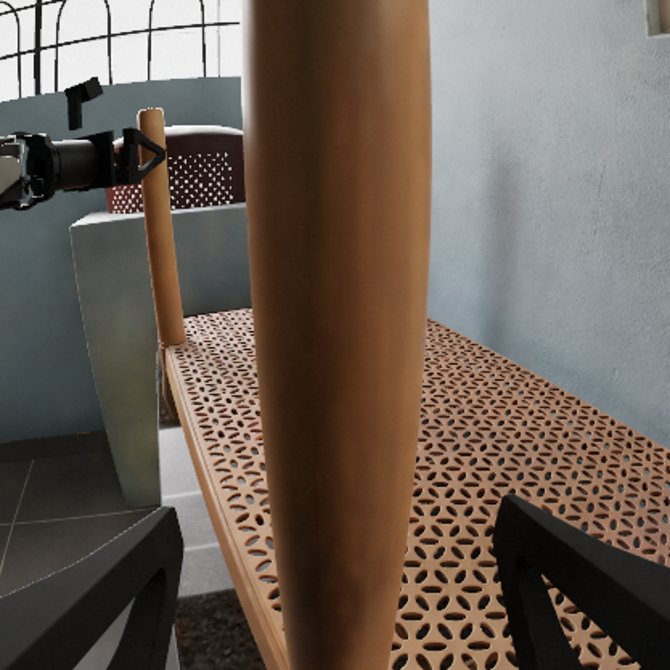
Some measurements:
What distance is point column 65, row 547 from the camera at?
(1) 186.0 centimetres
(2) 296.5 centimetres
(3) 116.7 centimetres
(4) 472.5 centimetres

(3) 116.7 centimetres

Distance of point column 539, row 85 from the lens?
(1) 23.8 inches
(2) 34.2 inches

(1) 23.8 inches

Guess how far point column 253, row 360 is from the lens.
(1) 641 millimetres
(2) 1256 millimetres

(1) 641 millimetres

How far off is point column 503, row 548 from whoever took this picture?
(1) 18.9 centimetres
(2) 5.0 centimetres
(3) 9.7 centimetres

(3) 9.7 centimetres

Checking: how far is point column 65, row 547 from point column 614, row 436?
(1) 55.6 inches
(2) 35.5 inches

(1) 55.6 inches

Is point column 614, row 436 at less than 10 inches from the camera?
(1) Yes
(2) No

(2) No

